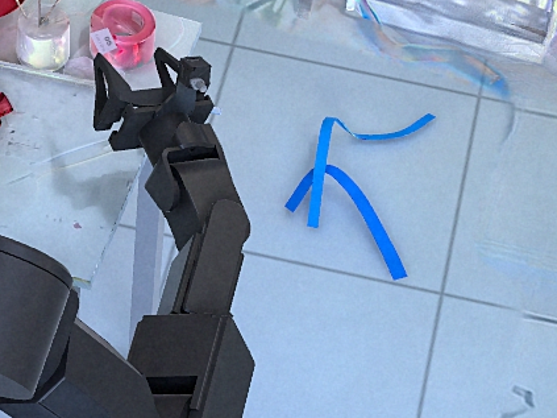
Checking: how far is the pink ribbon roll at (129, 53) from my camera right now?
Around 2.48 meters

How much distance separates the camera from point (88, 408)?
Around 1.86 meters

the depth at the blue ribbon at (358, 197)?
Around 3.28 meters

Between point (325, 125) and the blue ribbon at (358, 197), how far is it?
Around 0.12 meters

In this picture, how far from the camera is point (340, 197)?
Around 3.34 meters

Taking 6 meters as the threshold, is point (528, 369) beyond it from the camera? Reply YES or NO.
NO

